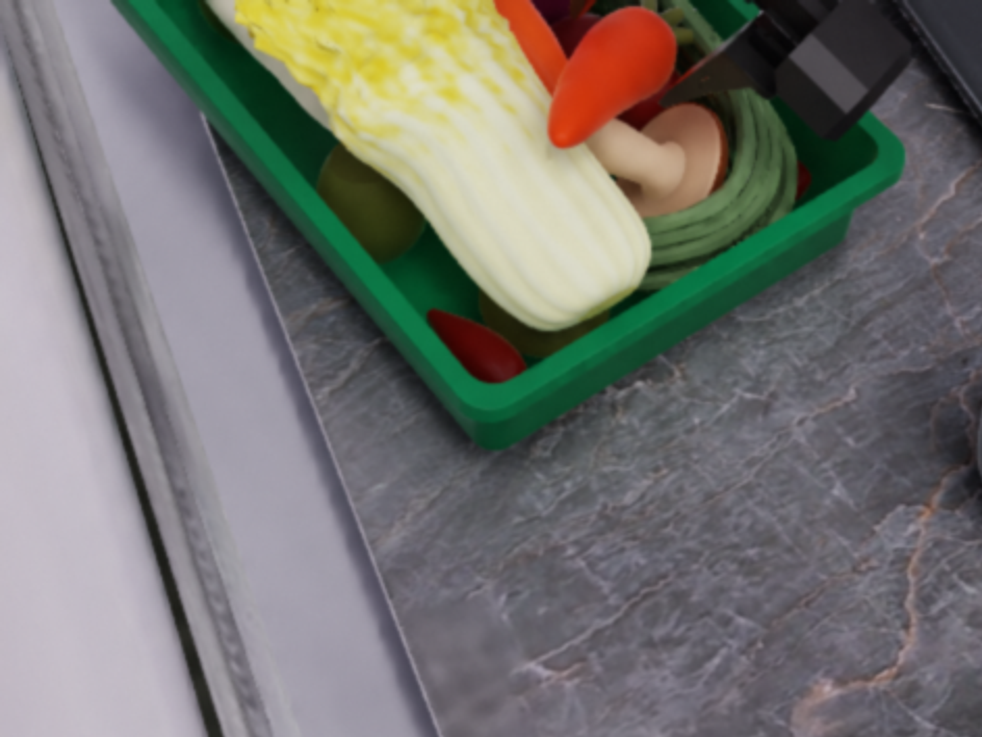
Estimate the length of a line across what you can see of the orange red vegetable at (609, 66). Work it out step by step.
True size ≈ 4.0 cm
Edge pixels: (586, 32), (635, 104)
Apparent size = √((635 - 586)² + (104 - 32)²) = 87 px
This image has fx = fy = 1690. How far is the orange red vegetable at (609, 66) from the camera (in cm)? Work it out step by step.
Depth = focal length × true size / apparent size = 1690 × 4.0 / 87 = 77.7 cm
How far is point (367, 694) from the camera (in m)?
0.805
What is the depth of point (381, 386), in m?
0.755
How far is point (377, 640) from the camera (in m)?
0.821
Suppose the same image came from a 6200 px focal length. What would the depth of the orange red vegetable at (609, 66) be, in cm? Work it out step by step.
Depth = focal length × true size / apparent size = 6200 × 4.0 / 87 = 285.1 cm
